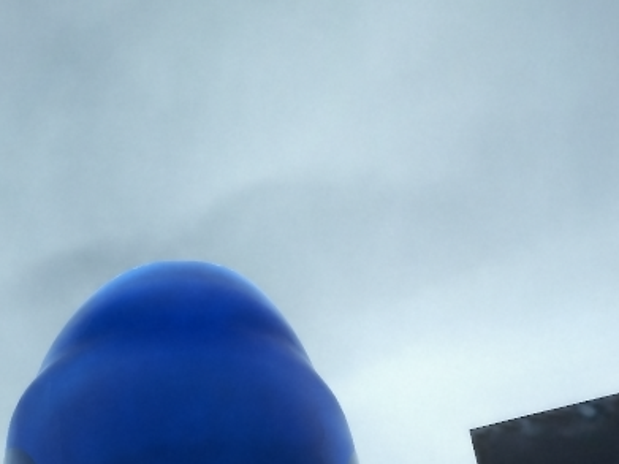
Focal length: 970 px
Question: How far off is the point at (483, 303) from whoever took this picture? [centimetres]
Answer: 21.6 cm.

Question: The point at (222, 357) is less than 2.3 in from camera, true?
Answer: Nope.

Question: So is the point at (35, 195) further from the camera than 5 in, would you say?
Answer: Yep.

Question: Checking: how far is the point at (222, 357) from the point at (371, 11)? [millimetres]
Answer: 79 mm.

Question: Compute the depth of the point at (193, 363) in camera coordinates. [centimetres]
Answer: 12.4 cm.

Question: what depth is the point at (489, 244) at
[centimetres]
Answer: 20.9 cm.

